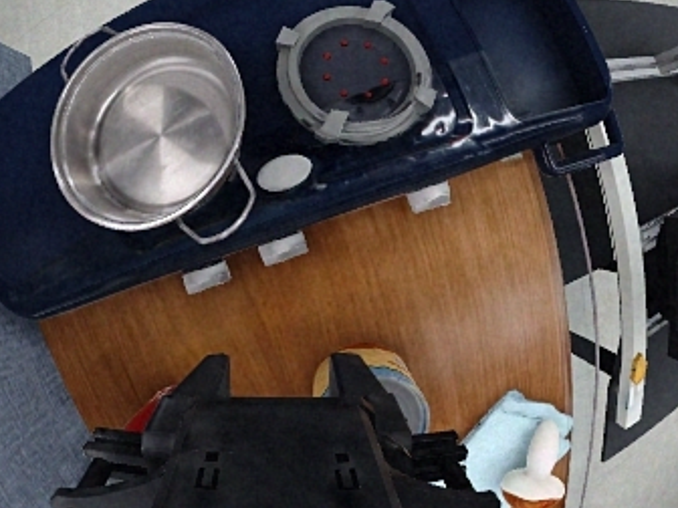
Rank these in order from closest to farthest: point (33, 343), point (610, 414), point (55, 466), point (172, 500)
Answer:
1. point (172, 500)
2. point (55, 466)
3. point (33, 343)
4. point (610, 414)

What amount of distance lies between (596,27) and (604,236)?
708 millimetres

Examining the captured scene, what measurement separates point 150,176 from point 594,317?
30.2 centimetres

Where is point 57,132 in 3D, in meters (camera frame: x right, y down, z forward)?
(-0.134, -0.064, 0.134)

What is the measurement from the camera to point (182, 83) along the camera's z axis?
16.5cm

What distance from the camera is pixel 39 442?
0.176 metres

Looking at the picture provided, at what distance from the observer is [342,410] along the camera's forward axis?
0.051 metres

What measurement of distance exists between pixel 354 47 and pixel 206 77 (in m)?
0.080

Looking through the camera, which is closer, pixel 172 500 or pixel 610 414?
pixel 172 500

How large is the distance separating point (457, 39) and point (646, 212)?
0.292 meters

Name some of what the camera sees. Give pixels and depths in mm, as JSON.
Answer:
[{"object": "silver metal pot", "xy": [160, 136], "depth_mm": 166}]

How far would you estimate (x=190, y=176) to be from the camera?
0.169 m

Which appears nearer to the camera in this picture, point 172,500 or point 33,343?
point 172,500

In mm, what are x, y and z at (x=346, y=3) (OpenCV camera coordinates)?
(10, -145, 179)

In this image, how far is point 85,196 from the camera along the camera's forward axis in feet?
0.471

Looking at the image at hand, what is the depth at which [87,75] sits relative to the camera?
0.137 meters

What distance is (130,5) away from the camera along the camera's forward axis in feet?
2.696

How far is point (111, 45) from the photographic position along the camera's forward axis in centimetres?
13.3
